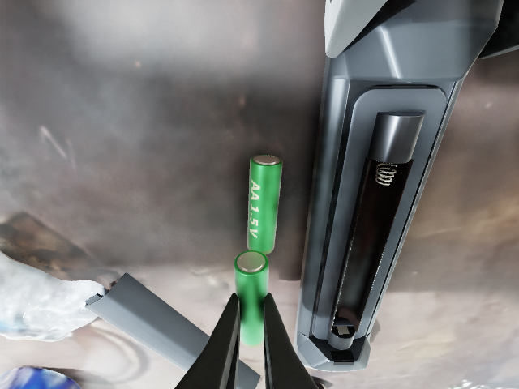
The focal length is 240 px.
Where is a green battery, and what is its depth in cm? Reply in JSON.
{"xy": [258, 238], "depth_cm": 11.5}
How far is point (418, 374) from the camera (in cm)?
20.5
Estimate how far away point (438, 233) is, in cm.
13.2
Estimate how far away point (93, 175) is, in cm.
11.4
